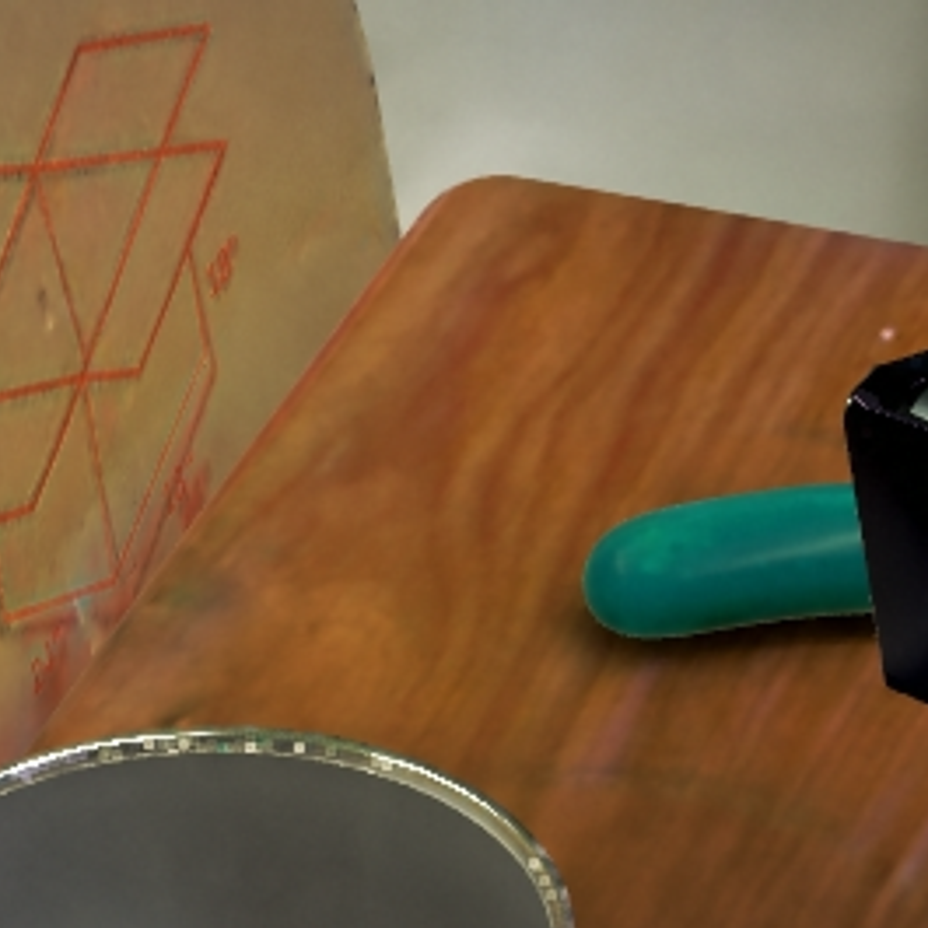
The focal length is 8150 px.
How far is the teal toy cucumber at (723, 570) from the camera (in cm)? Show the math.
Actual span ≈ 2.3 cm
Edges: (714, 497), (731, 626)
Apparent span = sqrt((731 - 714)^2 + (626 - 497)^2) = 130 px
Depth = focal length * actual span / apparent span = 8150 * 2.3 / 130 = 144.2 cm
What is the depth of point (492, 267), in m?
1.528
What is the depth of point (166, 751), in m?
1.319
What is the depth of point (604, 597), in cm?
141.6
